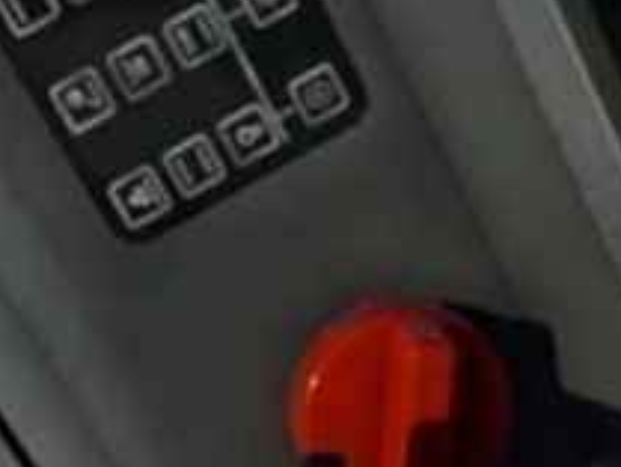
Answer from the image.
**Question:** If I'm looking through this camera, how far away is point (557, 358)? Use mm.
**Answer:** Seen from the camera, point (557, 358) lies at a depth of 213 mm.

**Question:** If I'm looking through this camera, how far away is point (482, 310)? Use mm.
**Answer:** Seen from the camera, point (482, 310) lies at a depth of 210 mm.

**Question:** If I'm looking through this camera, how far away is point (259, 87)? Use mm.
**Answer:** Seen from the camera, point (259, 87) lies at a depth of 195 mm.

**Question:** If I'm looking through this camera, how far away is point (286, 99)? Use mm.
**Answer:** Seen from the camera, point (286, 99) lies at a depth of 197 mm.

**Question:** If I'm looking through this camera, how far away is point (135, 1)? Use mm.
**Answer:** Seen from the camera, point (135, 1) lies at a depth of 189 mm.

